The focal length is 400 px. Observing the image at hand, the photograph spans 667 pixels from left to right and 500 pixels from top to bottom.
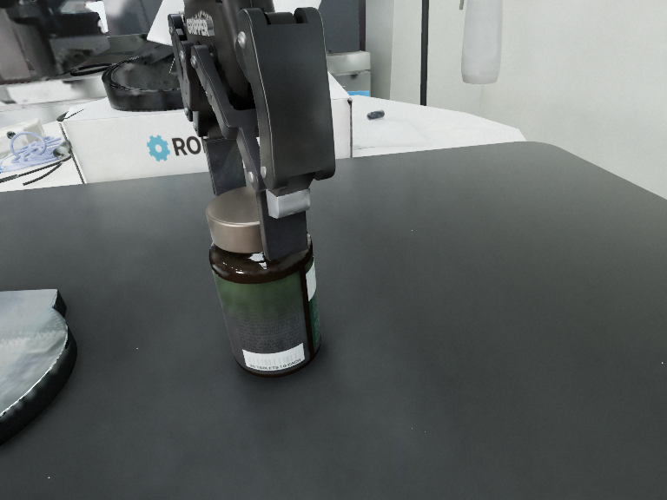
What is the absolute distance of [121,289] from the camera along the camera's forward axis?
1.200 feet

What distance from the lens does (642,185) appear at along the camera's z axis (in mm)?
1335

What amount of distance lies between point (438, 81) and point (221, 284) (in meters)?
1.96

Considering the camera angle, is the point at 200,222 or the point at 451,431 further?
the point at 200,222

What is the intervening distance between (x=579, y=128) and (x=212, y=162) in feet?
5.48

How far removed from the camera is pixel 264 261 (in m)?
0.22

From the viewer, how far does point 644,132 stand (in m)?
1.29

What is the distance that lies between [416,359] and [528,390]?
0.231 ft

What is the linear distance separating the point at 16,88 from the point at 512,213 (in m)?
1.63

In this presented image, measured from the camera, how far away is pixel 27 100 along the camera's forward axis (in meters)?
1.38

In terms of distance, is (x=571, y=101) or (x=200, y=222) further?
(x=571, y=101)

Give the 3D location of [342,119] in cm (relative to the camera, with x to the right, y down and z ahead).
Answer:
(1.4, -20.4, 62.7)

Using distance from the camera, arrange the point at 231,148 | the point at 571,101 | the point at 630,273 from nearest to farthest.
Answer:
the point at 231,148 < the point at 630,273 < the point at 571,101

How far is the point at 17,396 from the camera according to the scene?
0.24 meters

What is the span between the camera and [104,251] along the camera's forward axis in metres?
0.43

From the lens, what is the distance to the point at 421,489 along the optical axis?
0.669 feet

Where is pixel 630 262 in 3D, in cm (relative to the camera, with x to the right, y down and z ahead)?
(26.5, 1.1, 36.0)

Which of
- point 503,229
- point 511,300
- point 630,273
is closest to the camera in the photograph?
point 511,300

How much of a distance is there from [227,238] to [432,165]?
1.452 ft

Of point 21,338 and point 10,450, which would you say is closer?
point 10,450

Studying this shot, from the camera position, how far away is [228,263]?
8.86 inches

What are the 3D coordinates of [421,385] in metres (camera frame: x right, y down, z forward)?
(0.057, 0.087, 0.258)

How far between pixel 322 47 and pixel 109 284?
327 mm
